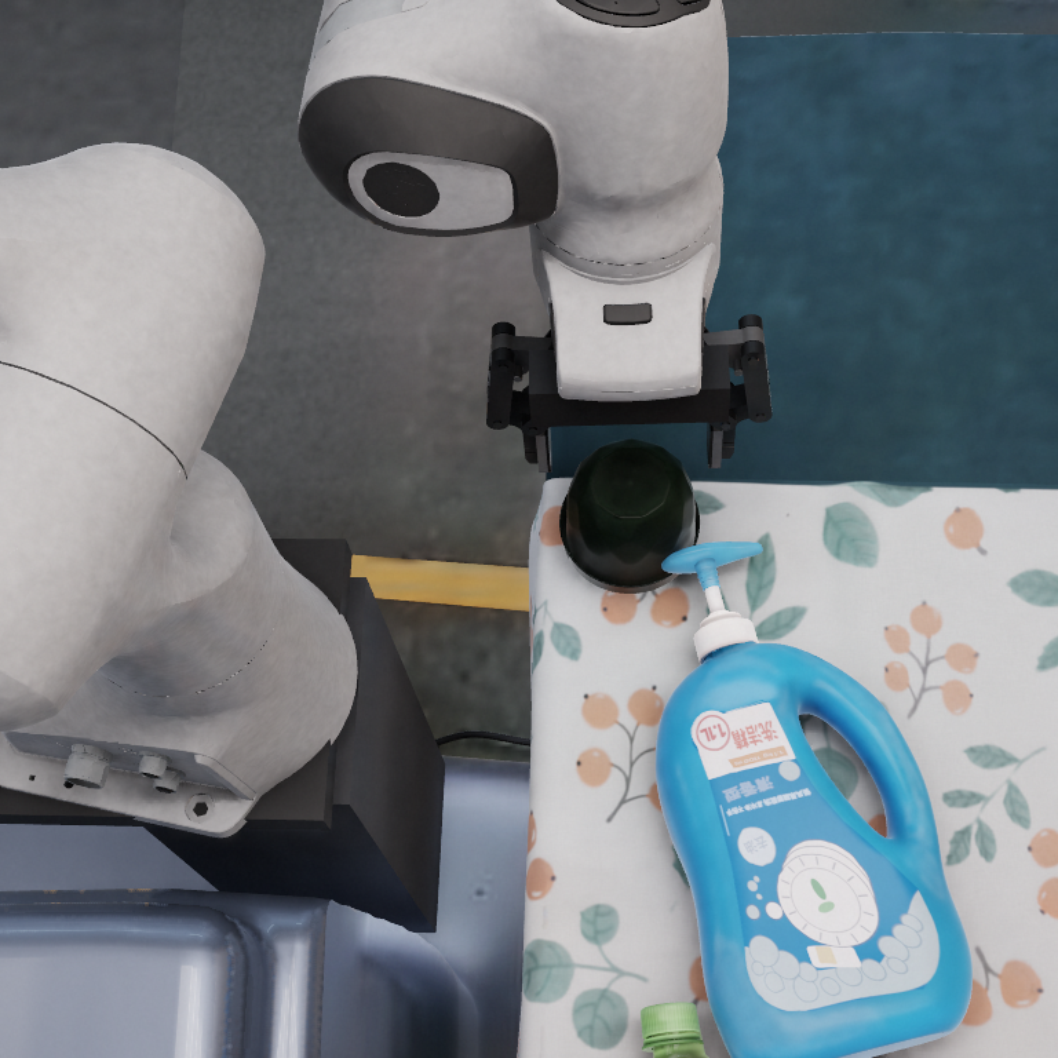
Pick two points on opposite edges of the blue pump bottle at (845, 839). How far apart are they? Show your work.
Physical span ≈ 13.5 cm
Edges: (687, 879), (933, 818)
Apparent span = √((933 − 687)² + (879 − 818)²) = 253 px
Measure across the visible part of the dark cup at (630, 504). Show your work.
Physical span ≈ 8.8 cm
Edges: (630, 438), (630, 585)
Apparent span = 585 − 438 = 147 px
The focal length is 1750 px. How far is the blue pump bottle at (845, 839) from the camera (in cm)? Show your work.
Depth = focal length × physical span ÷ apparent span = 1750 × 13.5 ÷ 253 = 93.4 cm
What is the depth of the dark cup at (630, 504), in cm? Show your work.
Depth = focal length × physical span ÷ apparent span = 1750 × 8.8 ÷ 147 = 104.8 cm
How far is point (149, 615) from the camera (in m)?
0.72
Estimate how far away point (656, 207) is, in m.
0.74
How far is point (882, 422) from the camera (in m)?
1.08
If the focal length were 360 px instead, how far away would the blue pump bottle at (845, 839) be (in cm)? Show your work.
Depth = focal length × physical span ÷ apparent span = 360 × 13.5 ÷ 253 = 19.2 cm
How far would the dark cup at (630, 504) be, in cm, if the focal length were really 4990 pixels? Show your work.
Depth = focal length × physical span ÷ apparent span = 4990 × 8.8 ÷ 147 = 298.7 cm
